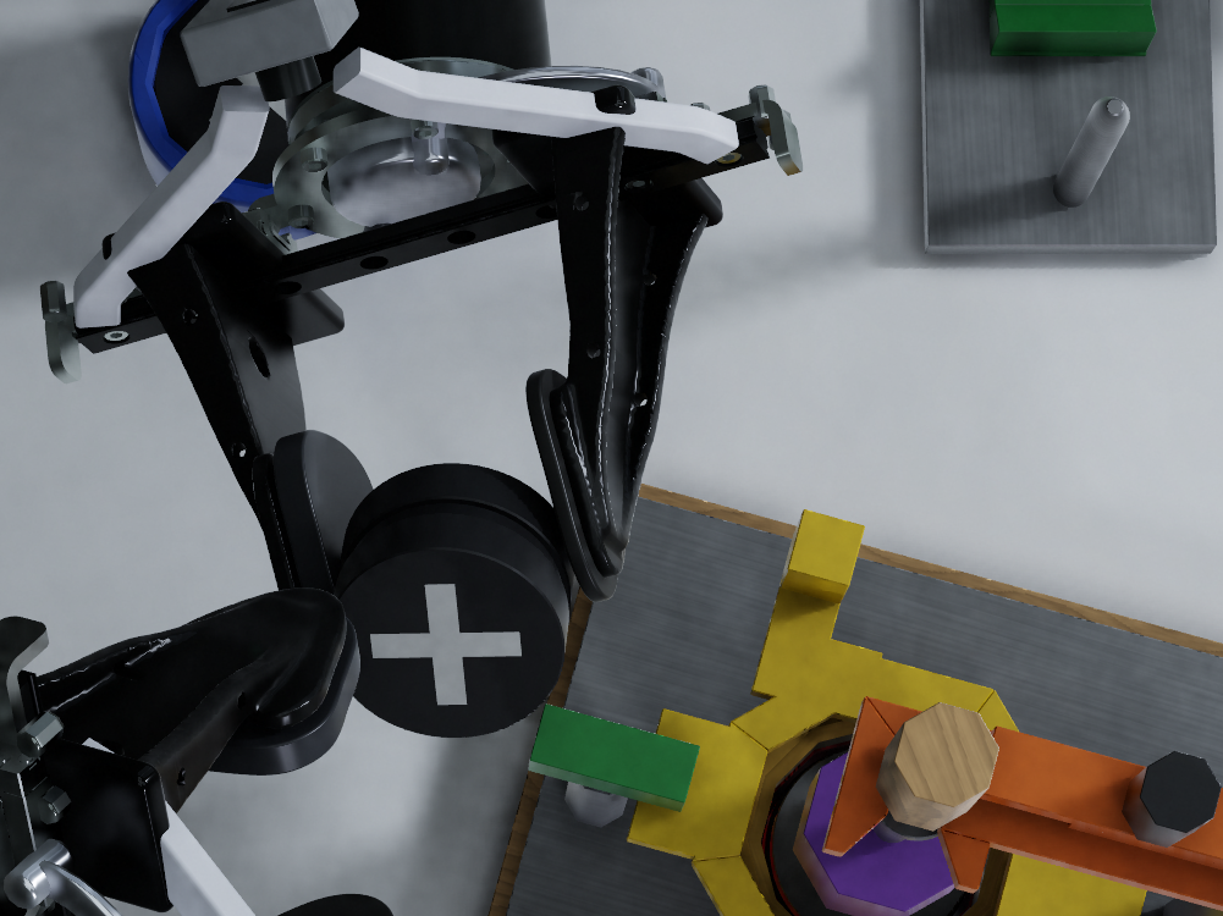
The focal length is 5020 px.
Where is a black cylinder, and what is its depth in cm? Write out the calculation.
Pixel: (422, 574)
Edges: (436, 736), (468, 464)
Size in the image = √((468 - 436)² + (736 - 464)²) = 274 px
Real size ≈ 5.6 cm
Depth = focal length · real size / size in the image = 5020 · 5.6 / 274 = 102.6 cm
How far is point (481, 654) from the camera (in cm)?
100.4
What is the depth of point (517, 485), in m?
1.01
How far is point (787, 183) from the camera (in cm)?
121.7
